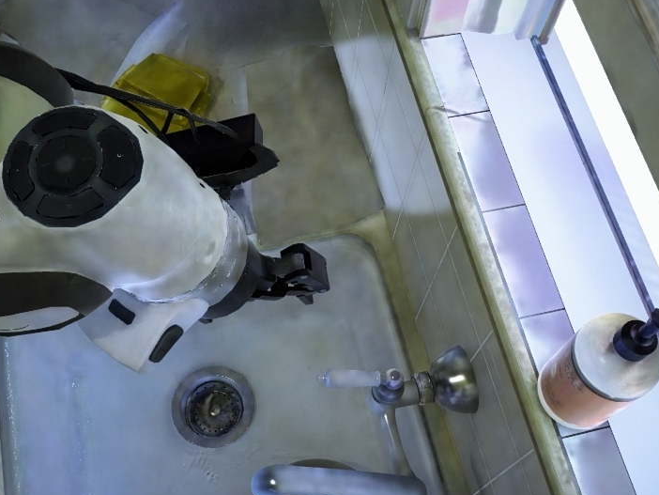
As the crow flies, the faucet spout at (270, 477) to pixel (479, 13) is 20.2in.
A straight line from the faucet handle at (365, 377) to the soap bottle at (603, 381) would be 10.0in long.
The depth of pixel (15, 465) is 37.9in.
